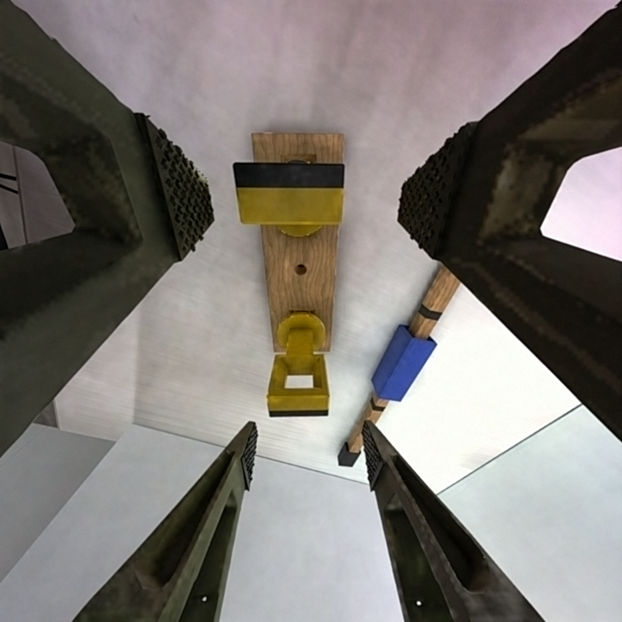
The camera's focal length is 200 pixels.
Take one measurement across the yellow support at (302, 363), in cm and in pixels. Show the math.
Actual size ~ 3.5 cm
Edges: (273, 364), (325, 363)
Apparent size = sqrt((325 - 273)**2 + (364 - 363)**2) = 52 px
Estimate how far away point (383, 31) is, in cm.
13.3
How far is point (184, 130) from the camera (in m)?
0.15
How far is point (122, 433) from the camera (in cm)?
32.7
